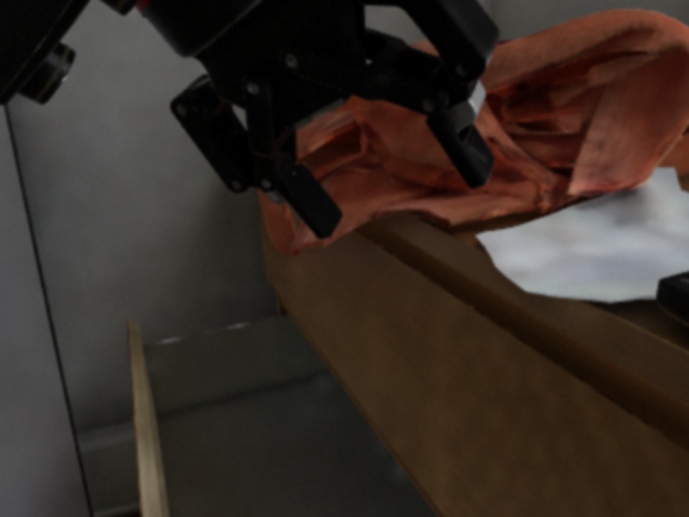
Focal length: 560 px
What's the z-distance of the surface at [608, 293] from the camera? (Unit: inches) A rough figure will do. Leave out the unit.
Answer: 11
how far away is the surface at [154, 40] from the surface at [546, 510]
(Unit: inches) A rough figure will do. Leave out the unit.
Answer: 34
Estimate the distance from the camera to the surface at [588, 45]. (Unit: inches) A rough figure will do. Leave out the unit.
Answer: 14
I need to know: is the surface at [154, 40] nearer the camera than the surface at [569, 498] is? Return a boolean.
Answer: false
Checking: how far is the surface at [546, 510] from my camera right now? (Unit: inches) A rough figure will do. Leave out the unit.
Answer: 14
